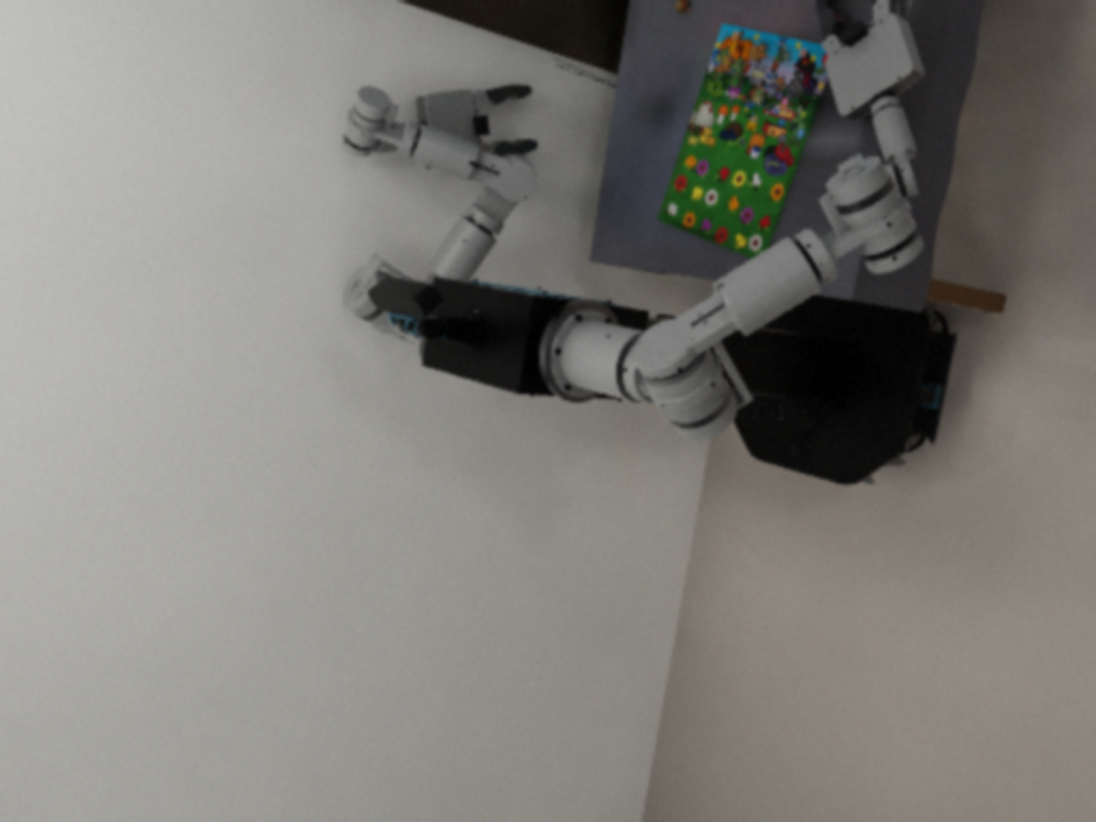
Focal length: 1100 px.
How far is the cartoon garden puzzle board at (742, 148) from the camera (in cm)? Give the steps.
Actual span: about 42.1 cm
Edge pixels: (711, 241), (780, 36)
Apparent span = sqrt((780 - 711)^2 + (241 - 36)^2) = 216 px
Distance = focal length * actual span / apparent span = 1100 * 42.1 / 216 = 214.4 cm
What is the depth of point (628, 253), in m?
2.460
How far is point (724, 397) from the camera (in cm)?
167.4
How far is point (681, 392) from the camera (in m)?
1.633
